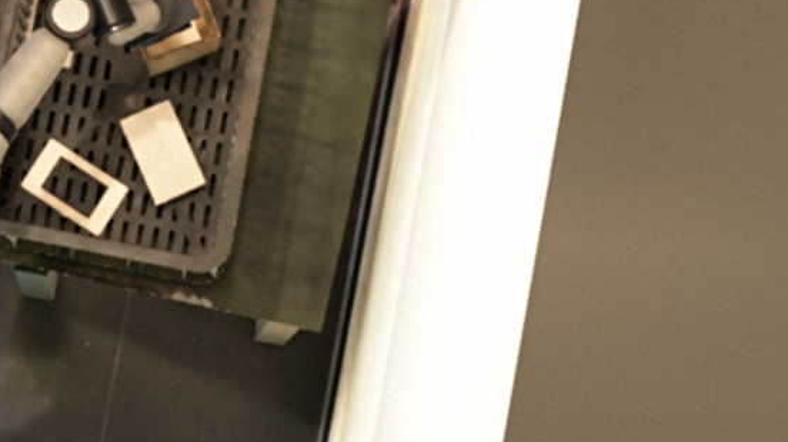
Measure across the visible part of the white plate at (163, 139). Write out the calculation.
Physical span ≈ 12.0 cm
Edges: (144, 111), (181, 195)
Apparent span = √((181 - 144)² + (195 - 111)²) = 92 px
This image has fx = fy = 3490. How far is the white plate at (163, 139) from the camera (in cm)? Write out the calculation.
Distance from the camera = focal length · physical span / apparent span = 3490 · 12.0 / 92 = 455.2 cm
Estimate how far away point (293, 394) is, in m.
5.054
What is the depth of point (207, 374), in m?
5.060
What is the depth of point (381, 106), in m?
5.000
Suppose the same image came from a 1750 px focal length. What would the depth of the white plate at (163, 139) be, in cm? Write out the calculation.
Distance from the camera = focal length · physical span / apparent span = 1750 · 12.0 / 92 = 228.3 cm
